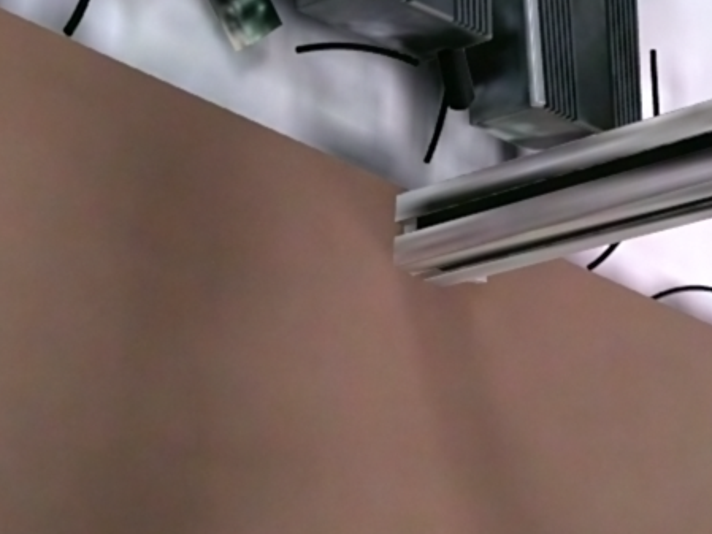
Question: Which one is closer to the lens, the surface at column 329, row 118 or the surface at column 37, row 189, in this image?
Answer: The surface at column 37, row 189

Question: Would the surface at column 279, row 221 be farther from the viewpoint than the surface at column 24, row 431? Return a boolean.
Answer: True

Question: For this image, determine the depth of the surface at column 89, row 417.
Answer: Around 78.5cm

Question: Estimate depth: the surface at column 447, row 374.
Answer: Around 96.5cm

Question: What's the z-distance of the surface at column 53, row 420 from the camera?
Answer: Around 77.0cm

